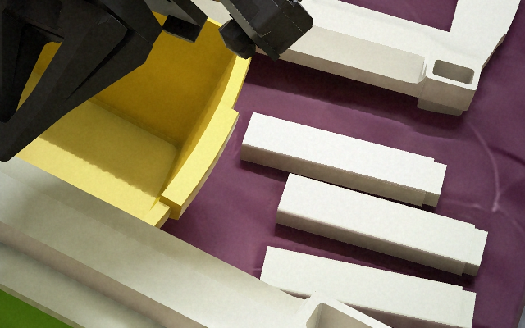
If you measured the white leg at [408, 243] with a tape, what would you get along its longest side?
0.16 m.
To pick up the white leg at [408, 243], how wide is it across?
0.04 m.
